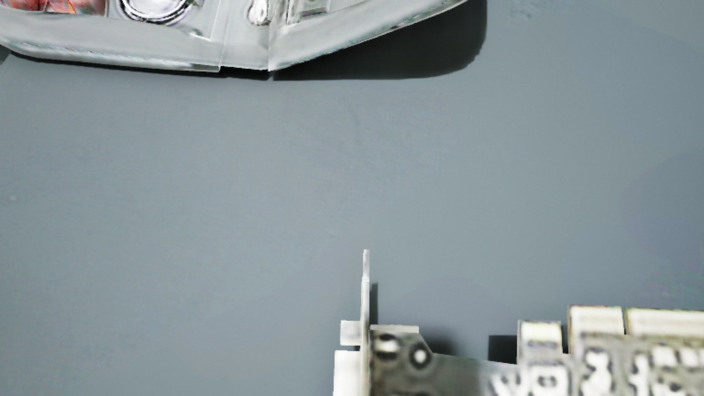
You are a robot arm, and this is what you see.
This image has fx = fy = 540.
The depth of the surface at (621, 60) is 212 millimetres.
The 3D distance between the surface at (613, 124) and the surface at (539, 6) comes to 62 millimetres.
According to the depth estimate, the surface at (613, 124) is 198 millimetres from the camera.
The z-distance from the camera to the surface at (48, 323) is 167 millimetres.
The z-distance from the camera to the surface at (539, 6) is 225 millimetres.
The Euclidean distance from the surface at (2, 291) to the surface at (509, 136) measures 180 millimetres.
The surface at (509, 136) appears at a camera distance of 196 millimetres.
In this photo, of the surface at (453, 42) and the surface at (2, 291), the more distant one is the surface at (453, 42).
